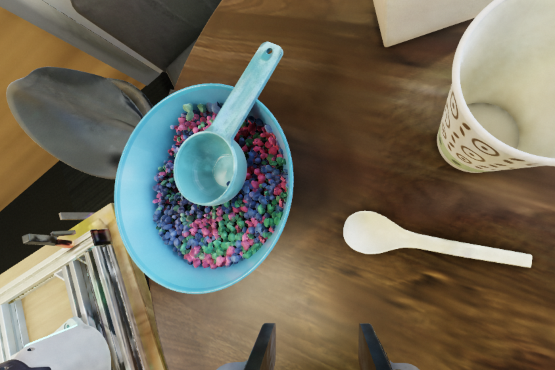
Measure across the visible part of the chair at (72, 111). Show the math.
Actual size ~ 35.0 cm
Edge pixels: (50, 154), (92, 73)
Size in pixels = sqrt((92 - 50)**2 + (154 - 73)**2) = 91 px
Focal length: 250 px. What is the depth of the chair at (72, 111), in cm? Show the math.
Distance = focal length * actual size / size in pixels = 250 * 35.0 / 91 = 96.2 cm
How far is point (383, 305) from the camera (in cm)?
21.9
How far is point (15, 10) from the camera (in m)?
1.13
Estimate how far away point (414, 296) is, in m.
0.21
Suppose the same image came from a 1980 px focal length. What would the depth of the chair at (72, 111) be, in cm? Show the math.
Distance = focal length * actual size / size in pixels = 1980 * 35.0 / 91 = 761.5 cm
